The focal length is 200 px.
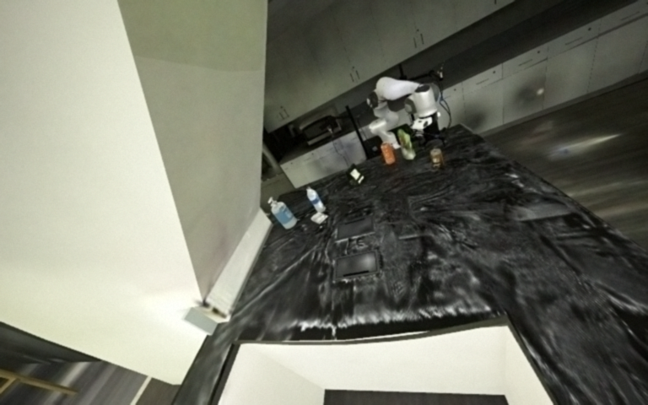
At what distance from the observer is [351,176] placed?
1.438 m

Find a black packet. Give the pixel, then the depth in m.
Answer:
(355, 180), 1.449 m

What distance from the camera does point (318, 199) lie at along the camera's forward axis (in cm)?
138.1

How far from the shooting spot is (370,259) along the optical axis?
926mm

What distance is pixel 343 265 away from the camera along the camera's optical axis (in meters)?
0.974

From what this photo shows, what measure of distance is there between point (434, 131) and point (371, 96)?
49.1cm

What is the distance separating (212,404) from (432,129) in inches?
62.74

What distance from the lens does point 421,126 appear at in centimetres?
102.7

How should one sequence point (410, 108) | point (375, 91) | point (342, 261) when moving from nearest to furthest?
point (342, 261)
point (410, 108)
point (375, 91)

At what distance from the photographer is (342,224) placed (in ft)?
4.008

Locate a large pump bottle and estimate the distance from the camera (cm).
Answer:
[284, 217], 140.6 cm

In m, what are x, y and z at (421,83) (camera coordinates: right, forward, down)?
(0.544, 1.122, -0.662)

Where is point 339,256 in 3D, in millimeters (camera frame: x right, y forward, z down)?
(80, 1028, 278)

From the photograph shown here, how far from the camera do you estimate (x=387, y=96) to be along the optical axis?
125.1cm

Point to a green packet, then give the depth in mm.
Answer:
(405,148), 1393 mm

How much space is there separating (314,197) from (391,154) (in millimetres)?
636

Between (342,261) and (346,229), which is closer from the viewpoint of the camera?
(342,261)

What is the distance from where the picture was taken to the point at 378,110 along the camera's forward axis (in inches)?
61.35

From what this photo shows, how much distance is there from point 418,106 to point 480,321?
0.941 m

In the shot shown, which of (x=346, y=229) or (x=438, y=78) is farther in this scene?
(x=438, y=78)
